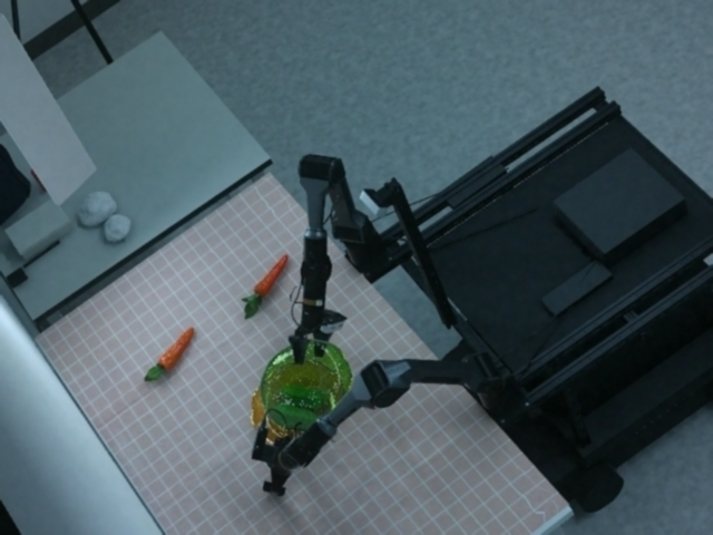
The additional distance from the camera to the pale grey box at (23,237), beyond the surface at (372,427), is 0.63 meters.
The distance from the surface at (237,457) to the pale grey box at (23,237) is 1.04 meters.
Seen from the camera, the orange carrot at (259,290) lies at a depth of 4.39 meters.
The depth at the black box at (602,212) is 4.24 meters.
